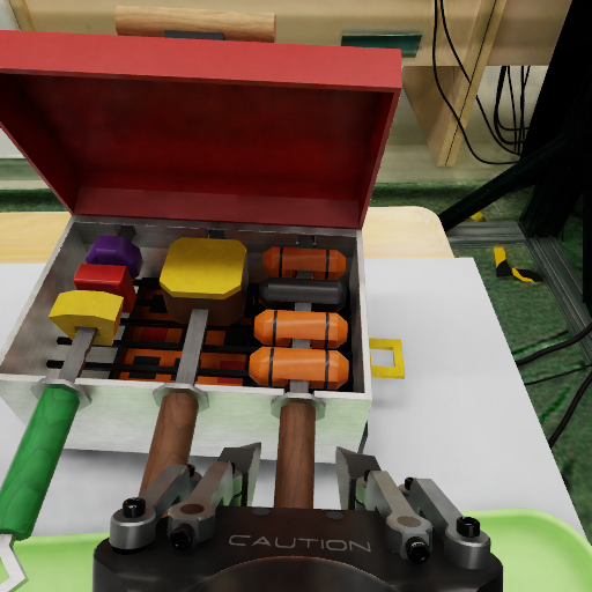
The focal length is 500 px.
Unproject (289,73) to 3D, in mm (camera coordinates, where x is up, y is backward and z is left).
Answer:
(99, -219, 3)

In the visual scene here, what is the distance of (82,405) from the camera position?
263 mm

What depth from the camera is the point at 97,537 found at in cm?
27.5

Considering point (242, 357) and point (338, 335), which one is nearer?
point (338, 335)

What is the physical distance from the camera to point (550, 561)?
0.285 metres

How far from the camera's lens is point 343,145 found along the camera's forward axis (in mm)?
301

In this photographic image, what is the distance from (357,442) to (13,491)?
0.581 ft

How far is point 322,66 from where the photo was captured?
0.221 m

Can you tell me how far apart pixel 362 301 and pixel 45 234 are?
348mm

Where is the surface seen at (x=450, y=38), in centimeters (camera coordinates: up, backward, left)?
(66.3, -127.6, -39.8)

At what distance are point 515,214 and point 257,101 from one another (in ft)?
4.526

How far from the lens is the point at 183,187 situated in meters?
0.343

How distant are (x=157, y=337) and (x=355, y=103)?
20.4 centimetres

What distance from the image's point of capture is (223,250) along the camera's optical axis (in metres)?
0.308

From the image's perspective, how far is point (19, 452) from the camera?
230 mm

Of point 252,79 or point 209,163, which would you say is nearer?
point 252,79

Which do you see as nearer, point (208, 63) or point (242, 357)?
point (208, 63)
